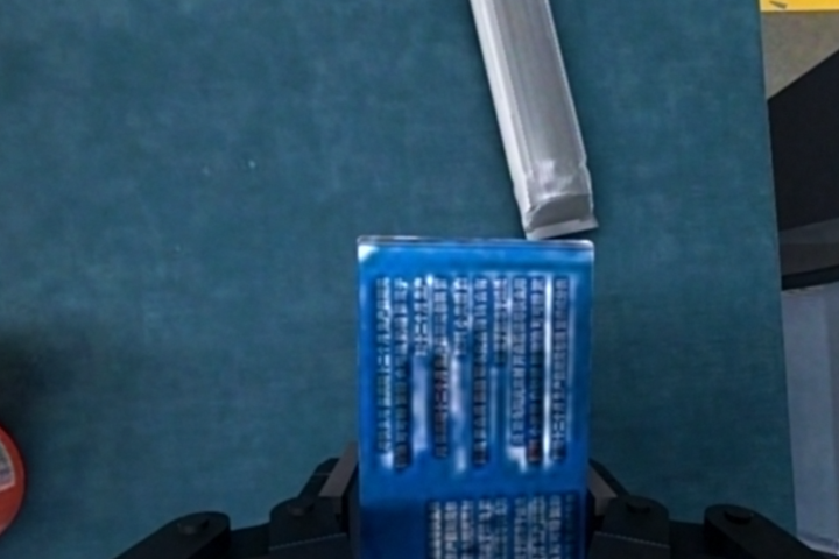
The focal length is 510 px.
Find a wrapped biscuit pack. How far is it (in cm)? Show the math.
Position in the image: (552, 151)
Endpoints: (484, 61), (559, 44)
Apparent size = √((559 - 484)² + (61 - 44)²) = 77 px
Physical size ≈ 4.0 cm
Depth = focal length × physical size / apparent size = 510 × 4.0 / 77 = 26.5 cm
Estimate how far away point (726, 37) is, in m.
0.299
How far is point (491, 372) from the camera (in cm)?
10.8
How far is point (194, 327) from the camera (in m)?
0.302
